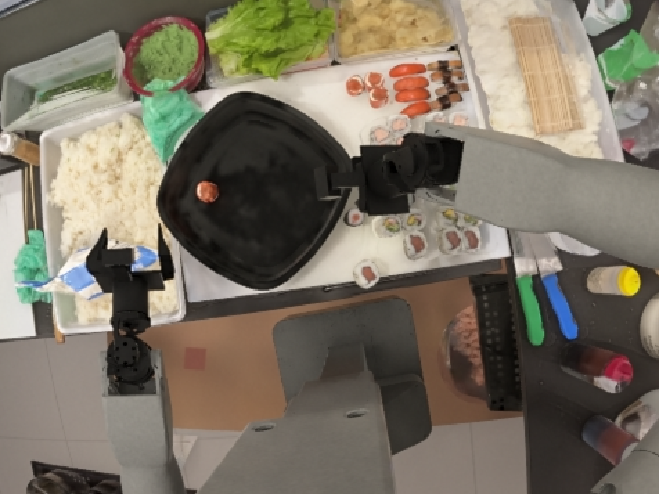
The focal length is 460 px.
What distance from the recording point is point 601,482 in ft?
1.054

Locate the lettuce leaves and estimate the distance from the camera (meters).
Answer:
(260, 44), 0.758 meters

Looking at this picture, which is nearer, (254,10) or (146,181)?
(254,10)

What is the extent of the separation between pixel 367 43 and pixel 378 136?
19.9 centimetres

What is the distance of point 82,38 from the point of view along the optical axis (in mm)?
811

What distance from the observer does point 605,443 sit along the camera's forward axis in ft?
2.366

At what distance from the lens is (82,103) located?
78.9 centimetres

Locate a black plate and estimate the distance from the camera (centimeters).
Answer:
[291,223], 82.1 centimeters

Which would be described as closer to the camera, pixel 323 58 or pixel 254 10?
pixel 254 10

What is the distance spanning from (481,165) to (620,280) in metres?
0.447

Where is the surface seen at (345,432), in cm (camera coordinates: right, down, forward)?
(2.0, 20.7, 48.7)

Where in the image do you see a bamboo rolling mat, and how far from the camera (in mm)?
[543,61], 819 mm

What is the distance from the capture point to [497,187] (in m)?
0.466

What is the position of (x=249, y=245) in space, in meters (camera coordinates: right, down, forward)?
(-0.143, -0.002, 0.824)

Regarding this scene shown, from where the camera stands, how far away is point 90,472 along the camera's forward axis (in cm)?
183.4

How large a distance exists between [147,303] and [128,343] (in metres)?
0.080

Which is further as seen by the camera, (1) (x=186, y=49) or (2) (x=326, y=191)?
(1) (x=186, y=49)

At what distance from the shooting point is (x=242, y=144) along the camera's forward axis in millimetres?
832

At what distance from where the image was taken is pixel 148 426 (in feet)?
1.900

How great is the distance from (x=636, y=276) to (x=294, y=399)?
2.290 feet
